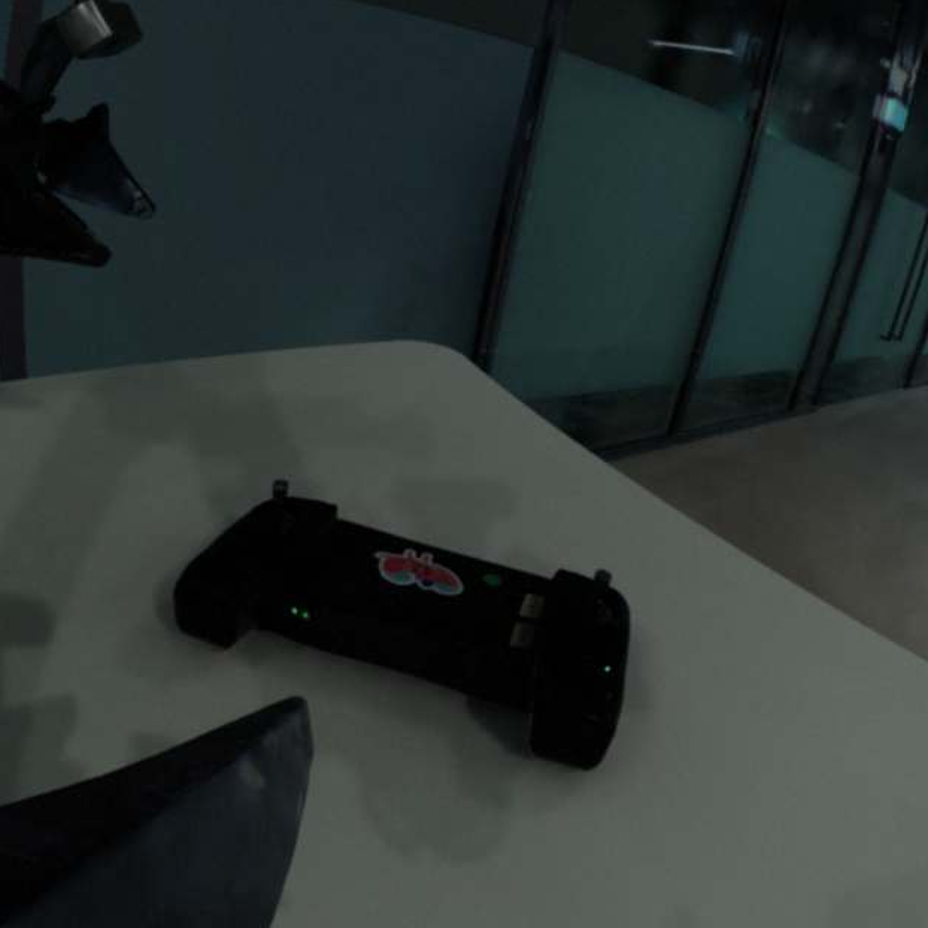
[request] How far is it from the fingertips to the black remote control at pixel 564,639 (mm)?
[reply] 231mm.
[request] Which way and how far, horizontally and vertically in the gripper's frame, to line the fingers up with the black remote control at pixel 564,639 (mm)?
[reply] Left: 5mm, then down: 73mm.
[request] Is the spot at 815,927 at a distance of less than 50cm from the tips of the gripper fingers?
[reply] Yes.
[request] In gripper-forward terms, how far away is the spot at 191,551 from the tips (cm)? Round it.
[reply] 28cm.
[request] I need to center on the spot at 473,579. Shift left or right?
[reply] Left.
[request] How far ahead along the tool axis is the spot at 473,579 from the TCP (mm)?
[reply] 274mm.
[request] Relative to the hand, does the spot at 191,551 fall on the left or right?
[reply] Left.
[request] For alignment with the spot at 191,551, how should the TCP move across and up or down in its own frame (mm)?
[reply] Left: 219mm, then down: 53mm.
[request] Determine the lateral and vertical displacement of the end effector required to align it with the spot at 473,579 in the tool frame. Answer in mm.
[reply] Left: 52mm, then down: 62mm.
